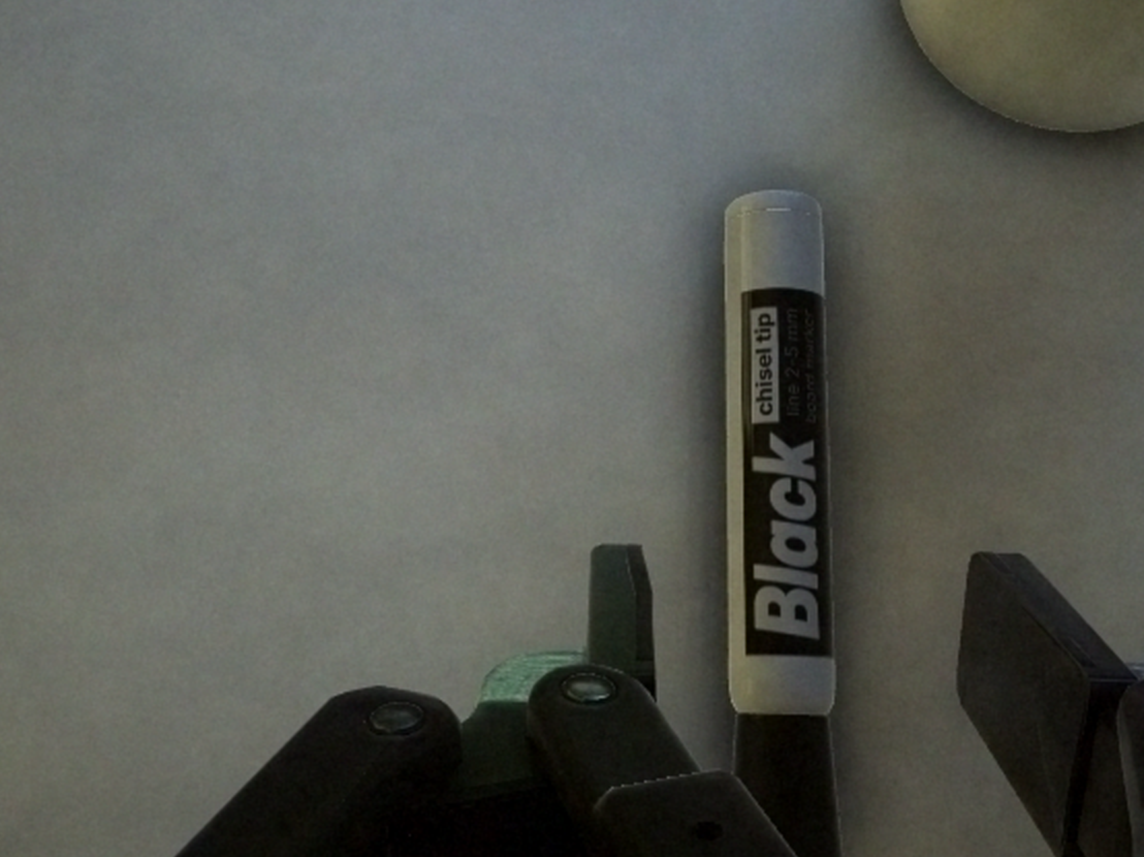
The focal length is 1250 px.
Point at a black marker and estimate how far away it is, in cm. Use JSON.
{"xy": [781, 430], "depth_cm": 21.3}
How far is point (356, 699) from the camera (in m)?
0.119
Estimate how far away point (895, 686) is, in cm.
22.2
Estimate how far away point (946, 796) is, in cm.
21.7
